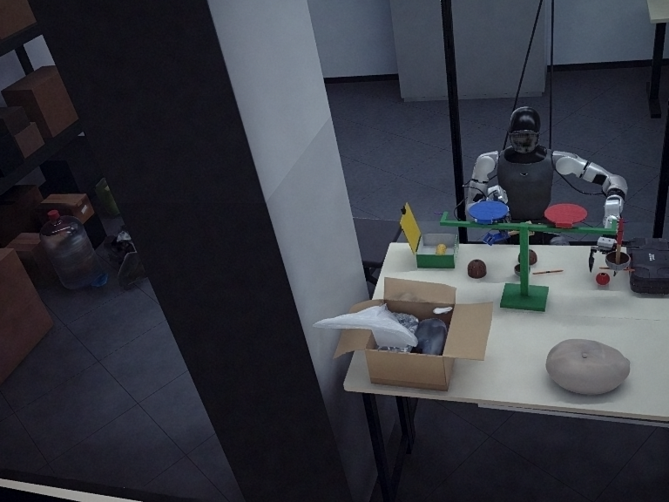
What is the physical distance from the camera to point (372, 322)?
1.996 meters

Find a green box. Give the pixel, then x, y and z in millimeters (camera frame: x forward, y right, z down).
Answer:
[411,233], at (2583, 297, -69)

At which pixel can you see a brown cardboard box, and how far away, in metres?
(458,340), 2.008 metres

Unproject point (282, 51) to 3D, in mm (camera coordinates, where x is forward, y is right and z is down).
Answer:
(1848, -143, -548)

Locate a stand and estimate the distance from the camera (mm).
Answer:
(515,299), 2331 mm

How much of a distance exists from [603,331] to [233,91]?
1.393 meters

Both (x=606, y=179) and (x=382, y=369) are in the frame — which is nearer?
(x=382, y=369)

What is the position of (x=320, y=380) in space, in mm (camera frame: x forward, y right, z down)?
(2166, -46, 418)

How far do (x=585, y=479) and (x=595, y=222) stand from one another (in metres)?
1.814

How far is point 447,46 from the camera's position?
3052 mm

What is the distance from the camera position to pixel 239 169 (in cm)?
174.0

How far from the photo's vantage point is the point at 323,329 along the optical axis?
7.158ft

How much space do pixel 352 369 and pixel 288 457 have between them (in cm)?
48.7

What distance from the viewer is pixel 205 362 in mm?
2249

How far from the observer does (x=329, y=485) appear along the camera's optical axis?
2.472m

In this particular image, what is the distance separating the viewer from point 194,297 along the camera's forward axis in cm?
207.4

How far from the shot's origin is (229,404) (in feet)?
7.709

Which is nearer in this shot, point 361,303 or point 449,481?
point 361,303

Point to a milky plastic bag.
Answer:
(372, 321)

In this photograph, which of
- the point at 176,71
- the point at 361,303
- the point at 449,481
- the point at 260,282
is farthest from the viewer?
the point at 449,481

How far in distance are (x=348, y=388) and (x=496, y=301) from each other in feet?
2.058
